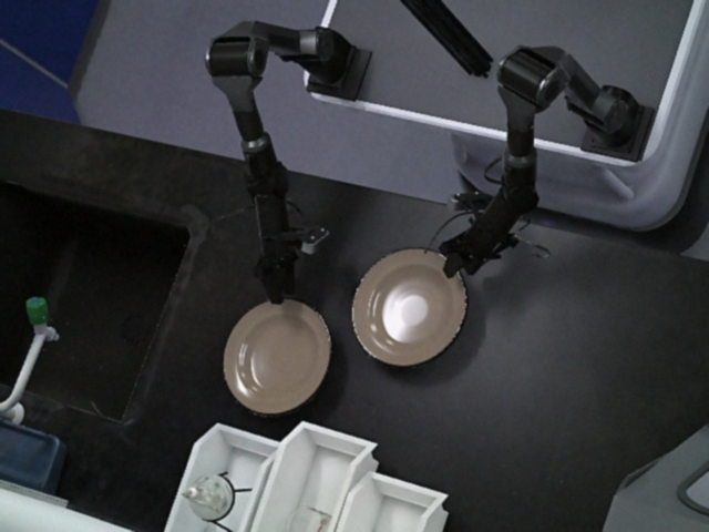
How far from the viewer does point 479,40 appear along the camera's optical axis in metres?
3.576

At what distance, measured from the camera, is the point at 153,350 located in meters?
3.667

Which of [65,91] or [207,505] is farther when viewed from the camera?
[65,91]

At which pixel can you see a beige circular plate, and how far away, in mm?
(293,354), 3509 mm

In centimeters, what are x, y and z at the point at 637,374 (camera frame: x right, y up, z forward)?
(49.6, -18.9, 325.6)

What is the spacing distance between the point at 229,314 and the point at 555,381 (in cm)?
68.4

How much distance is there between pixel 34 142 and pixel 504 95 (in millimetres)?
1263

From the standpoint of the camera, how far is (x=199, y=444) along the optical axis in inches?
135.12

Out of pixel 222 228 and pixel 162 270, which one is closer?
pixel 222 228

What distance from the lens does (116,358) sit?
4077 millimetres

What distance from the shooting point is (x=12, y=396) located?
3529mm

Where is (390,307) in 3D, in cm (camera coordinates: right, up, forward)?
(6.7, -7.7, 345.3)

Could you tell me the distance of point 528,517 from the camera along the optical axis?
3262mm

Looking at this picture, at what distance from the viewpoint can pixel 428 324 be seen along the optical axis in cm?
341.3

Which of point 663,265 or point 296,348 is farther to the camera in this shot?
point 296,348

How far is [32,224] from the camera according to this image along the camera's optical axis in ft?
13.443

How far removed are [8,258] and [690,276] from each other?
5.113 ft

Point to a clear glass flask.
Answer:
(209, 505)

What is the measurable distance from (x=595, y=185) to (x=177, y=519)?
3.696ft
